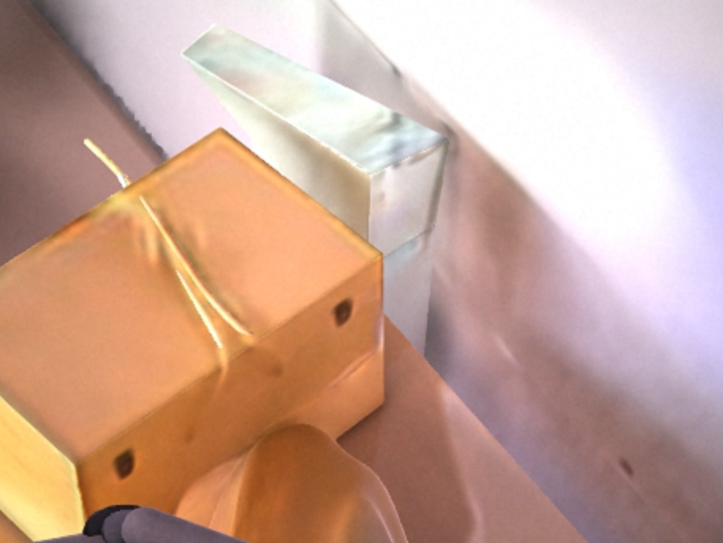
Give the depth of pixel (105, 382) relative to the camera. Answer in metres. 2.11 m
camera to pixel (429, 469) distance pls
Answer in metres. 2.34 m
How far is pixel (71, 295) from me, looking through this camera (metres)? 2.17 m
